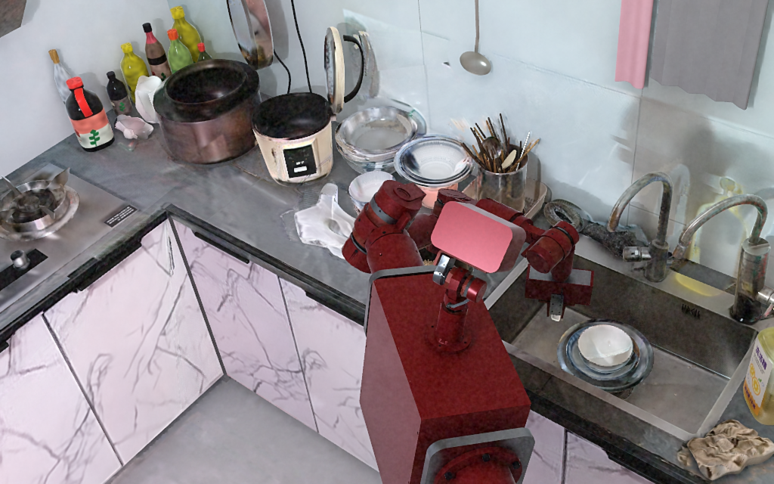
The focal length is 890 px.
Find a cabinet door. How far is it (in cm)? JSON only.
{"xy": [115, 355], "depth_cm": 251.9}
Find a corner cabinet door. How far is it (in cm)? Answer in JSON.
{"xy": [243, 336], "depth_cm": 266.0}
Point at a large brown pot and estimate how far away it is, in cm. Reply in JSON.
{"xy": [195, 124], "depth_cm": 248.2}
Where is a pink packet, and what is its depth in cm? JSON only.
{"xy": [143, 131], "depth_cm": 268.8}
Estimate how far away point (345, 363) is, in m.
2.322
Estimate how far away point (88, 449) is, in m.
2.574
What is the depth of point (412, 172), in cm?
230.1
